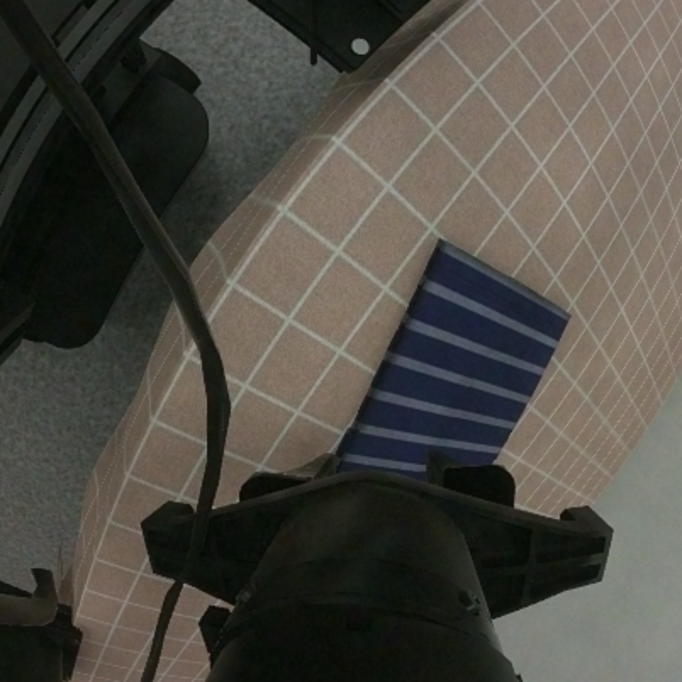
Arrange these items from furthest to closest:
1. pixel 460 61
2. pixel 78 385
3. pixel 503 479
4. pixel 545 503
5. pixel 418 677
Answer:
pixel 78 385, pixel 545 503, pixel 460 61, pixel 503 479, pixel 418 677

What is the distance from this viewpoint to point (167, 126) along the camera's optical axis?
0.601m

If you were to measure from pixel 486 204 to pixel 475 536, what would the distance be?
211 millimetres

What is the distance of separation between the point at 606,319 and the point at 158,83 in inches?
30.44

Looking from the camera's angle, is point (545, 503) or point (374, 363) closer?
point (374, 363)

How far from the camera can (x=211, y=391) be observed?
0.067 m

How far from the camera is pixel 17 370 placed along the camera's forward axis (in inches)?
31.80

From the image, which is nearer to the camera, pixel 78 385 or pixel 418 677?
pixel 418 677

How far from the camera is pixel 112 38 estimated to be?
0.496 ft

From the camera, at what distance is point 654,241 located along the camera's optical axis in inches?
12.51

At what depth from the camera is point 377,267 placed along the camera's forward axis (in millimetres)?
231

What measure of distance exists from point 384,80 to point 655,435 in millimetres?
595

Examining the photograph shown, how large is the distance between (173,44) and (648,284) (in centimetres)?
100.3

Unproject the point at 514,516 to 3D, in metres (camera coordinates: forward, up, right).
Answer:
(0.092, -0.047, 0.045)

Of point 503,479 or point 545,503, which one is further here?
point 545,503

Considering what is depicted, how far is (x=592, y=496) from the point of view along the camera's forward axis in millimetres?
472

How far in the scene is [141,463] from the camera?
22.4cm

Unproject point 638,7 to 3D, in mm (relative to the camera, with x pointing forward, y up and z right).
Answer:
(206, 328, 265)

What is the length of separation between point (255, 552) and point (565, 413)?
35.7 cm

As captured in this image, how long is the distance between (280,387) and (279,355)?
0.021m

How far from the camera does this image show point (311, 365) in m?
0.240

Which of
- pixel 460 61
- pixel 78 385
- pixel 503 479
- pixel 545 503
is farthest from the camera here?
pixel 78 385

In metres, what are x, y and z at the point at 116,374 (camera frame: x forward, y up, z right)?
(0.914, -0.078, -0.579)
